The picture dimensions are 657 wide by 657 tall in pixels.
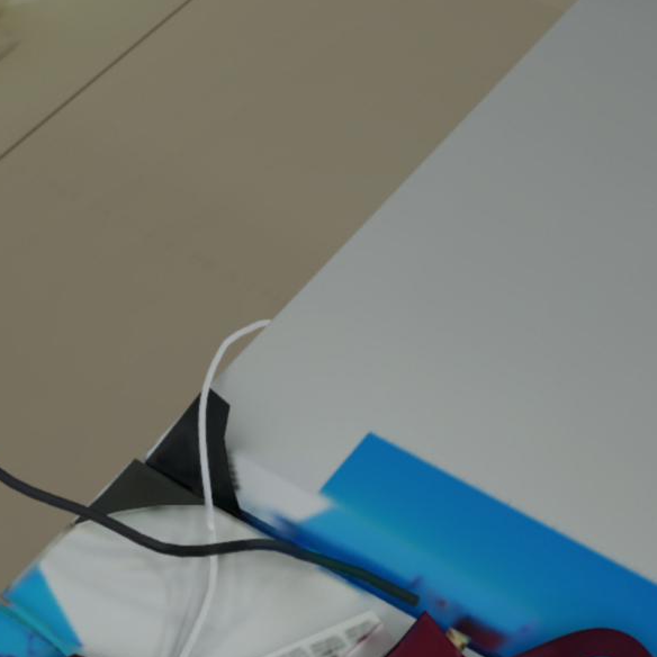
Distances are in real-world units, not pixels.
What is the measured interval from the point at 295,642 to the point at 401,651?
57 mm

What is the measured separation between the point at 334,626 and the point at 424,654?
5.4 cm

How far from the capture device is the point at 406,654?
0.890 meters

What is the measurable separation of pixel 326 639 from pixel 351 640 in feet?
0.041

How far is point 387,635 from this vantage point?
3.016ft

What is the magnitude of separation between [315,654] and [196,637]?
0.060m

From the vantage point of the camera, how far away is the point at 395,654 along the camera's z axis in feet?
2.921

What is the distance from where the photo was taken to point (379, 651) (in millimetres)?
913

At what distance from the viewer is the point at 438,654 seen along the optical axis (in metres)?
0.891

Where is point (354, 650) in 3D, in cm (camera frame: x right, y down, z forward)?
(1.3, 16.0, 91.3)

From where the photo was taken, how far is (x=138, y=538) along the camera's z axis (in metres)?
0.896

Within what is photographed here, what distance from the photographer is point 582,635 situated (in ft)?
2.991

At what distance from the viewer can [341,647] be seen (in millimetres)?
914

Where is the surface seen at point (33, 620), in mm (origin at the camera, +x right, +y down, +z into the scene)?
(-147, 145, 914)

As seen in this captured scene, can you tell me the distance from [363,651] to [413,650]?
3.2cm

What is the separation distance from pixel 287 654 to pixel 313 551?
0.061 meters

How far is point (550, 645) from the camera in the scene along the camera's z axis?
0.905 metres

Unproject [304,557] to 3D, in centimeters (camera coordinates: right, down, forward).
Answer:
(-1.2, 11.8, 94.6)
